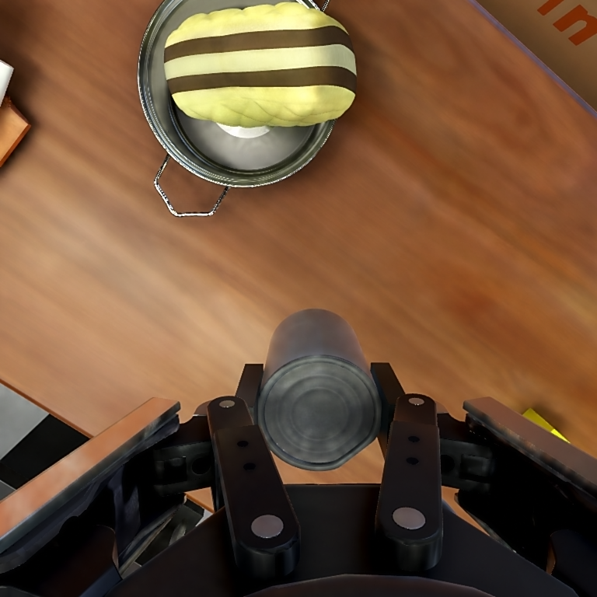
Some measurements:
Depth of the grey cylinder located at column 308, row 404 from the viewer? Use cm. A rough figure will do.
Looks like 16 cm.
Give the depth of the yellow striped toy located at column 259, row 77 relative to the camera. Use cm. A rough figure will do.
Somewhere near 19 cm.
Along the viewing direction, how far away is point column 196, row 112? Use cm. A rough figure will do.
Approximately 22 cm.
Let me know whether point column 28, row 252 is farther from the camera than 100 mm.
Yes
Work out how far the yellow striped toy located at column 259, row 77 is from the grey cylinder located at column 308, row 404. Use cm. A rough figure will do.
My estimate is 13 cm.
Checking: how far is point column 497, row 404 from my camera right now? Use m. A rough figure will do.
It's about 0.13 m away.
